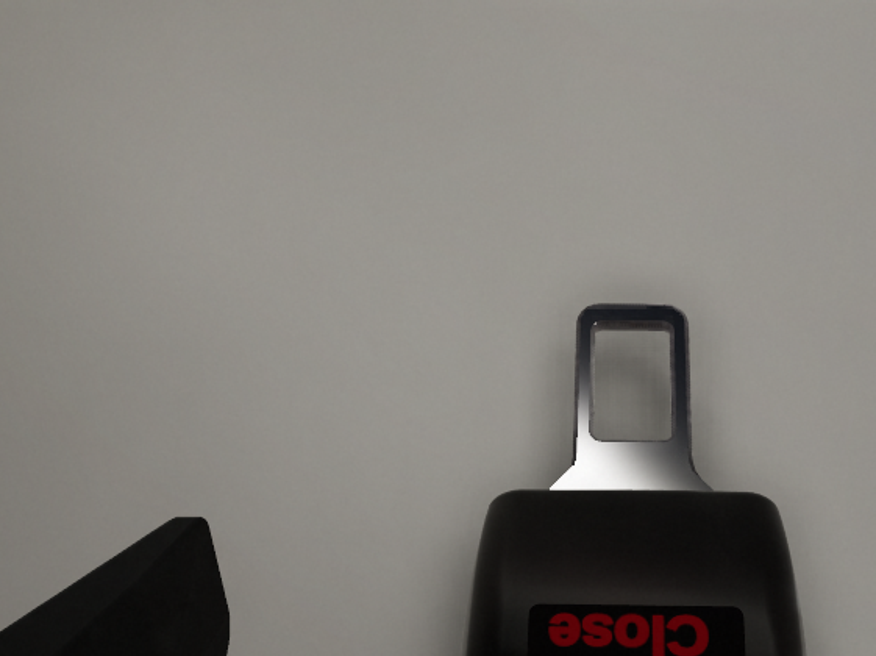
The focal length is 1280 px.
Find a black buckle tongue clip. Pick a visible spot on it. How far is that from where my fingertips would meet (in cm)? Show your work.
Where the fingertips would meet: at (623, 567), depth ~ 11.8 cm
Black buckle tongue clip: at (659, 558), depth ~ 18.6 cm
Forward = object depth - fingertip depth = 18.6 - 11.8 = 6.8 cm
Right of the fingertips ~ 0.8 cm
Down from the fingertips ~ 0.9 cm
Total distance = sqrt(forward**2 + right**2 + down**2) = sqrt(6.8**2 + 0.8**2 + 0.9**2) = 6.9 cm
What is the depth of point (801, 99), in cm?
27.4
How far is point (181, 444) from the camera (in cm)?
23.3
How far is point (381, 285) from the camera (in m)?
0.251
